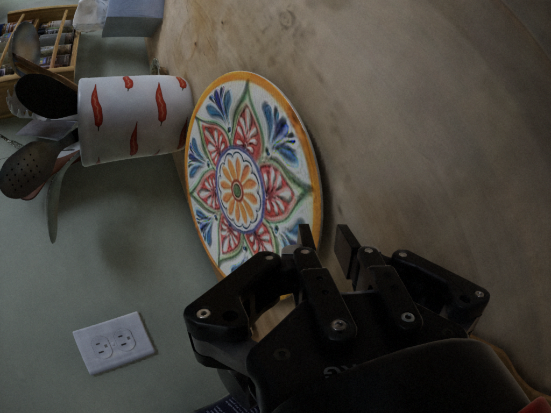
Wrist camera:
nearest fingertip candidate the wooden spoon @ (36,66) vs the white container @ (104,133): the white container
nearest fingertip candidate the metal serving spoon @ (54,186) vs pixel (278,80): pixel (278,80)
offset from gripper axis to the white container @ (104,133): left 26 cm, then up 8 cm
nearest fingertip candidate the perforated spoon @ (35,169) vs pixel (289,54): pixel (289,54)
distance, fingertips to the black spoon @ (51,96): 34 cm
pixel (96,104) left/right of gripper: left
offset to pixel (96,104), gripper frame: left 27 cm, then up 12 cm, then forward 13 cm
